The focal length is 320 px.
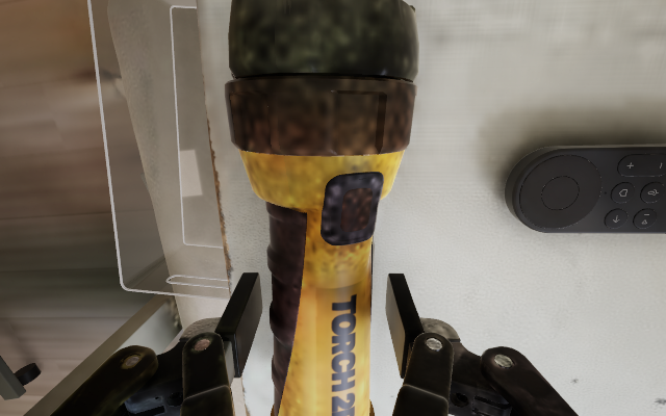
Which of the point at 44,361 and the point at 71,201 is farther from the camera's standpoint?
the point at 44,361

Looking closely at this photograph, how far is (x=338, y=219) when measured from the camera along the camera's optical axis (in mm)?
101

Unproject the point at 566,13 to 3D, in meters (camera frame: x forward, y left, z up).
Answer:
(0.131, -0.095, 0.079)

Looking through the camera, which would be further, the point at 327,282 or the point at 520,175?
the point at 520,175

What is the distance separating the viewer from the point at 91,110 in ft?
2.885

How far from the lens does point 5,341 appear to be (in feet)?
4.047

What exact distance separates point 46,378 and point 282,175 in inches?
69.23

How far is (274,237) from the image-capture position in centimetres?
11.9

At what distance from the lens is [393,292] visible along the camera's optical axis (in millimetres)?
127

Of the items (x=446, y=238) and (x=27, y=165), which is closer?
(x=446, y=238)

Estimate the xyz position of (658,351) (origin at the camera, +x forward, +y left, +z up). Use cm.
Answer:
(17.4, -17.5, -7.7)

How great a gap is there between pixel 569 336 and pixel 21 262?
1500 mm

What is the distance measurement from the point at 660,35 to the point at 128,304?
1327mm

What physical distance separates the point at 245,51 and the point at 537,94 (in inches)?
4.94

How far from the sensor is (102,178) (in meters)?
0.944

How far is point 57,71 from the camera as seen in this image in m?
0.855

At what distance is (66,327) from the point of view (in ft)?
3.826

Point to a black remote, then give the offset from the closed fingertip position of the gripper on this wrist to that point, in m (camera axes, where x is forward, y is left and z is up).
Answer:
(604,200), offset (-0.011, -0.121, 0.039)
